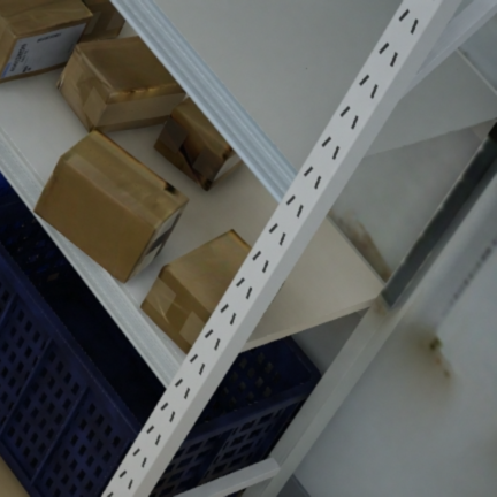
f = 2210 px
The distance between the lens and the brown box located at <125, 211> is 284 cm.
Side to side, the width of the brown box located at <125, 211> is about 18 cm.
